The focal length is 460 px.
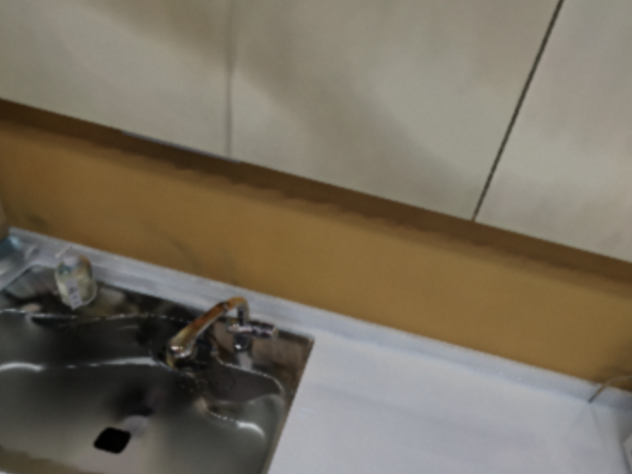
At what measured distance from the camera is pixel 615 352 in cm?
118.8

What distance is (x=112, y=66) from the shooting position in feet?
2.363

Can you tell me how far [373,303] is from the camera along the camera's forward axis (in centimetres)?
131.1

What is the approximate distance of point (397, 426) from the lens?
1.179 metres

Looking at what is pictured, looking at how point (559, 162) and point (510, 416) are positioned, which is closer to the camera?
point (559, 162)

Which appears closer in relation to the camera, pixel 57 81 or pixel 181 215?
pixel 57 81

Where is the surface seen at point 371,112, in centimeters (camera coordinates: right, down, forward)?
(8.5, -18.3, 64.7)

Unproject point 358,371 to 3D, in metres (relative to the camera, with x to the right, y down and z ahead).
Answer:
(0.127, 0.359, 1.288)

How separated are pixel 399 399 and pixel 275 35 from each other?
0.973m

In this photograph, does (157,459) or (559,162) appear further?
(157,459)

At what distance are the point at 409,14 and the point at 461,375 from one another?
1.057 metres

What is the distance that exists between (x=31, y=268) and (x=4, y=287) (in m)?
0.084

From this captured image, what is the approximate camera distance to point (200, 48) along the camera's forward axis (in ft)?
2.176

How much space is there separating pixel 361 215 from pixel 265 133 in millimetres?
479

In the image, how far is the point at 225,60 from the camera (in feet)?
2.176

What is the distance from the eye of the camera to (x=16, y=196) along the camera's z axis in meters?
1.423

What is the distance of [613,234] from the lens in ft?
2.148

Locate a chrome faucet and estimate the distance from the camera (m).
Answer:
(186, 356), 1.013 m
